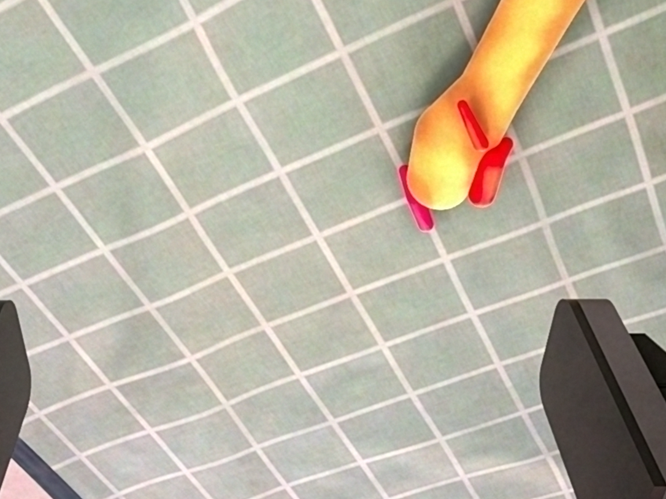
(1) Quick one: how much further out is the spot at column 49, row 255 than the spot at column 391, row 15? No need to be exact.
Solution: 2 in.
(2) Is the spot at column 590, row 368 located more distant from the camera compared to the yellow rubber chicken located at column 494, row 79?
Solution: No.
(3) Check which of the spot at column 359, row 283 and the spot at column 427, row 116 is farther from the camera.
Solution: The spot at column 359, row 283.
(4) Depth reading at the spot at column 78, row 467? No need to be exact.
Solution: 18 in.
